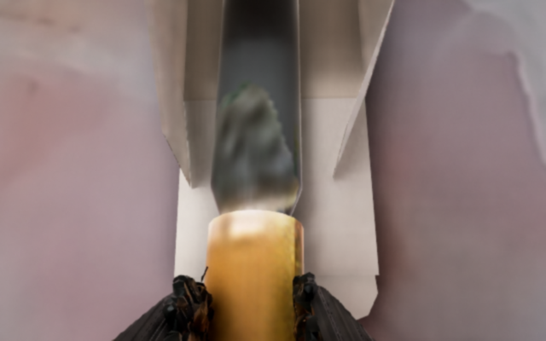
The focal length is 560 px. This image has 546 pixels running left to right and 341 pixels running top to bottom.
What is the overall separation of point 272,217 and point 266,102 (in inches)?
0.87

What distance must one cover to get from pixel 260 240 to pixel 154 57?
0.111 ft

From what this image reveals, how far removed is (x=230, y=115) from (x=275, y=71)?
0.01m

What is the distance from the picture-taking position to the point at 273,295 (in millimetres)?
84

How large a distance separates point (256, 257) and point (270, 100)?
0.03 m

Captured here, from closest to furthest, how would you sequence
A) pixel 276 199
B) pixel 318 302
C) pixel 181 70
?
pixel 318 302
pixel 276 199
pixel 181 70

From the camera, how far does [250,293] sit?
0.273 feet

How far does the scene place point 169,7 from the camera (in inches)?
4.30

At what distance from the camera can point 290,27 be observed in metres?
0.11

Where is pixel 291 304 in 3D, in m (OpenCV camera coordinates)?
(0.003, 0.020, 0.085)

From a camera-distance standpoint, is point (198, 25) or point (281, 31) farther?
point (198, 25)

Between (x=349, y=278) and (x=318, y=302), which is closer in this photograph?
(x=318, y=302)

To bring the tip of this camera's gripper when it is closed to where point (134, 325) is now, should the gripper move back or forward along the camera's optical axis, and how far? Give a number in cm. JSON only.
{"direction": "back", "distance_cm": 2.2}

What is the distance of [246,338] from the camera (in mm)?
80

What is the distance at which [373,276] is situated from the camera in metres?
0.11

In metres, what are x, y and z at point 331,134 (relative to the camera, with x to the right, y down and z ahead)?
(0.013, -0.008, 0.121)

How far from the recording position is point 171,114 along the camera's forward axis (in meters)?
0.10

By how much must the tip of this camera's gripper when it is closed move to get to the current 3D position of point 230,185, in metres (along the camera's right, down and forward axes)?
(-0.004, -0.020, 0.008)

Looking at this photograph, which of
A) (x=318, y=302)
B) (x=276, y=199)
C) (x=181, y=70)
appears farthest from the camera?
(x=181, y=70)

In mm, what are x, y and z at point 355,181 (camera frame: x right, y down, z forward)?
(17, 2, 117)

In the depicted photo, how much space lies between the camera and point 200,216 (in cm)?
11.5

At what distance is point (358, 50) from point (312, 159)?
0.03m

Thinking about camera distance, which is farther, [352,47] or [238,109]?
[352,47]

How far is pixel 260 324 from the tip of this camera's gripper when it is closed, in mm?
5

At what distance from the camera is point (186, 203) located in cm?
11.6
